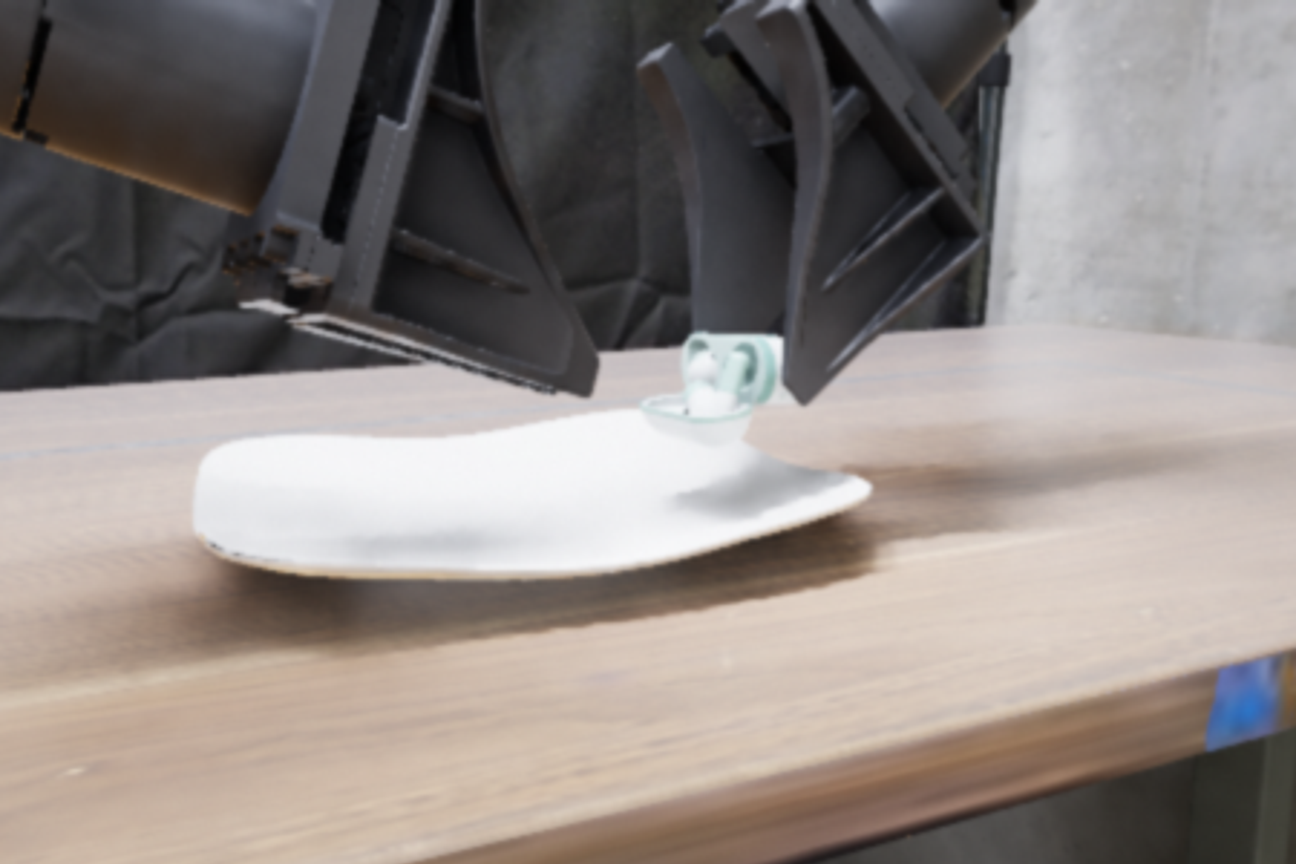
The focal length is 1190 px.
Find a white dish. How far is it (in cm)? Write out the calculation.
Pixel: (272, 502)
Edges: (193, 524), (843, 474)
Size in pixels = √((843 - 193)² + (524 - 474)²) = 652 px
Actual size ≈ 22.0 cm
Depth = focal length × actual size / size in pixels = 1190 × 22.0 / 652 = 40.2 cm
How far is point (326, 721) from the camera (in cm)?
27.2
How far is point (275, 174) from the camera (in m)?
0.290
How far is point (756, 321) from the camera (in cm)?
44.8
